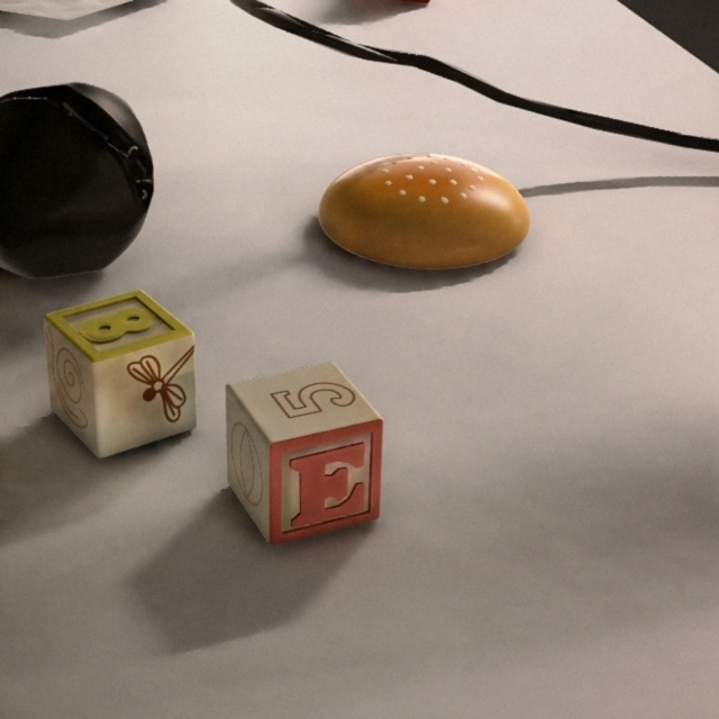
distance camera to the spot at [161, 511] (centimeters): 41
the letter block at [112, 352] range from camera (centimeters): 42
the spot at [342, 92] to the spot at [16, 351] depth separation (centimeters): 19
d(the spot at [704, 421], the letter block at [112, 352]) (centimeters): 17
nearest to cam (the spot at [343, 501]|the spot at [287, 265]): spot at [343, 501]
